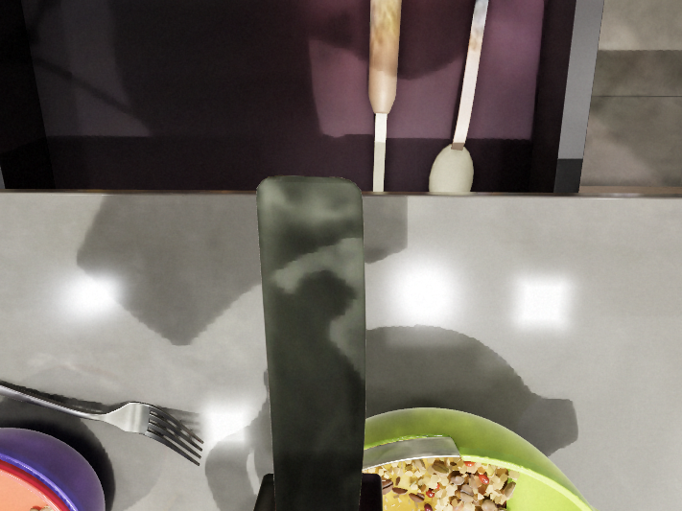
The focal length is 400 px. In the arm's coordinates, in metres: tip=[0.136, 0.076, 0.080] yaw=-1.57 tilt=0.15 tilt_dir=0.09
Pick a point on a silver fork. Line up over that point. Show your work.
Silver fork: at (121, 419)
Where the gripper would land: (350, 323)
Error right in the image ≈ -0.157 m
Error up in the image ≈ -0.069 m
Image right, in the arm's axes = (cos(yaw), sin(yaw)) = (cos(-1.57), sin(-1.57)) = (0.001, -1.000)
Image up, in the arm's axes = (-sin(yaw), cos(yaw)) = (1.000, 0.001)
Move = error right × image right + error up × image up = -0.157 × (0.001, -1.000) + (-0.069) × (1.000, 0.001) = (-0.069, 0.157) m
New position = tip + move = (0.136, 0.076) + (-0.069, 0.157) = (0.067, 0.233) m
Distance to move = √((-0.069)² + 0.157²) = 0.171 m
Lined up already (within 0.02 m)? 0.171 ≥ 0.02, so no
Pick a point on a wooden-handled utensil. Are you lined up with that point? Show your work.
Wooden-handled utensil: at (388, 81)
Where the gripper would land: (350, 323)
Error right in the image ≈ 0.025 m
Error up in the image ≈ 0.163 m
Image right, in the arm's axes = (cos(yaw), sin(yaw)) = (cos(-1.57), sin(-1.57)) = (0.001, -1.000)
Image up, in the arm's axes = (-sin(yaw), cos(yaw)) = (1.000, 0.001)
Move = error right × image right + error up × image up = 0.025 × (0.001, -1.000) + 0.163 × (1.000, 0.001) = (0.163, -0.025) m
New position = tip + move = (0.136, 0.076) + (0.163, -0.025) = (0.299, 0.051) m
Distance to move = √(0.163² + (-0.025)²) = 0.165 m
Lined up (within 0.02 m)? 0.165 ≥ 0.02, so no
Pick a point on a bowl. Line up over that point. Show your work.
Bowl: at (61, 473)
Where the gripper would land: (350, 323)
Error right in the image ≈ -0.177 m
Error up in the image ≈ -0.086 m
Image right, in the arm's axes = (cos(yaw), sin(yaw)) = (cos(-1.57), sin(-1.57)) = (0.001, -1.000)
Image up, in the arm's axes = (-sin(yaw), cos(yaw)) = (1.000, 0.001)
Move = error right × image right + error up × image up = -0.177 × (0.001, -1.000) + (-0.086) × (1.000, 0.001) = (-0.086, 0.177) m
New position = tip + move = (0.136, 0.076) + (-0.086, 0.177) = (0.050, 0.253) m
Distance to move = √((-0.086)² + 0.177²) = 0.197 m
Lined up already (within 0.02 m)? 0.197 ≥ 0.02, so no
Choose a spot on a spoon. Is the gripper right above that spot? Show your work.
Spoon: at (450, 165)
Where the gripper would land: (350, 323)
Error right in the image ≈ 0.079 m
Error up in the image ≈ 0.101 m
Image right, in the arm's axes = (cos(yaw), sin(yaw)) = (cos(-1.57), sin(-1.57)) = (0.001, -1.000)
Image up, in the arm's axes = (-sin(yaw), cos(yaw)) = (1.000, 0.001)
Move = error right × image right + error up × image up = 0.079 × (0.001, -1.000) + 0.101 × (1.000, 0.001) = (0.101, -0.079) m
New position = tip + move = (0.136, 0.076) + (0.101, -0.079) = (0.237, -0.003) m
Distance to move = √(0.101² + (-0.079)²) = 0.128 m
Lined up (within 0.02 m)? 0.128 ≥ 0.02, so no
